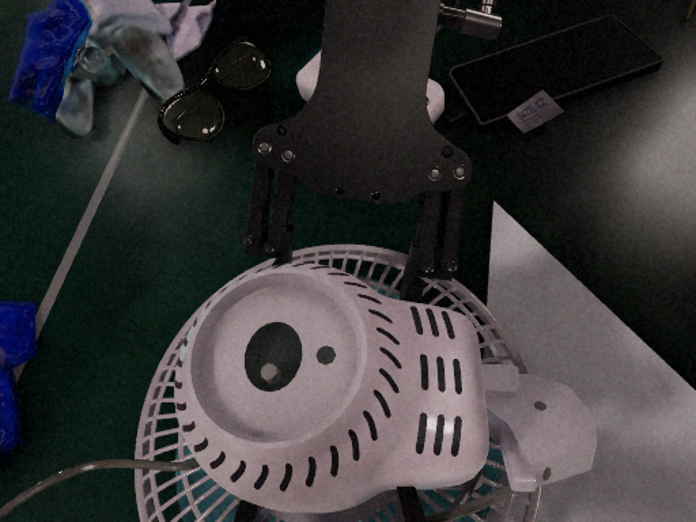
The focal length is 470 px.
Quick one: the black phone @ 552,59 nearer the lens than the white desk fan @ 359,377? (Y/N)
N
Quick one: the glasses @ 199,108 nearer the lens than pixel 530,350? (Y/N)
N
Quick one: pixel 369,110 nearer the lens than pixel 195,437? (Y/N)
N
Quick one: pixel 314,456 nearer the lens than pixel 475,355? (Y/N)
Y
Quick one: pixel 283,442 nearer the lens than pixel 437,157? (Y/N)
Y
